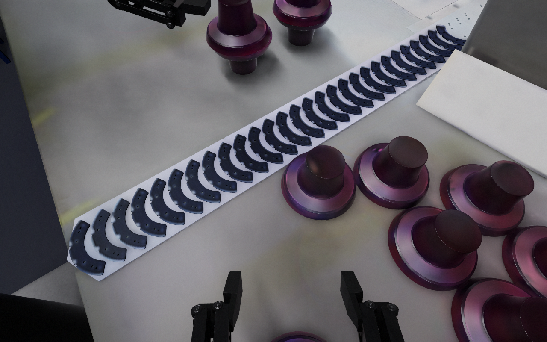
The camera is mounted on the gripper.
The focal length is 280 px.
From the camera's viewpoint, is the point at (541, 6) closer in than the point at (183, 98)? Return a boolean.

true

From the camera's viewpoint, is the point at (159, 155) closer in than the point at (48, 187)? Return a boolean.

true

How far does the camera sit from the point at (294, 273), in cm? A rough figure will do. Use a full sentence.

In this image, the depth of the point at (294, 273) is roughly 26 cm.

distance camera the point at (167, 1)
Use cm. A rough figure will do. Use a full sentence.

As far as I can tell, the point at (167, 1) is 23 cm from the camera.

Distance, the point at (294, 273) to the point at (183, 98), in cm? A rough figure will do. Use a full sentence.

The vector from the point at (294, 273) to the point at (183, 98) has a length of 25 cm.

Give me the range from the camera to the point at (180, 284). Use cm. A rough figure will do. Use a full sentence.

The point at (180, 284) lies at roughly 25 cm from the camera.

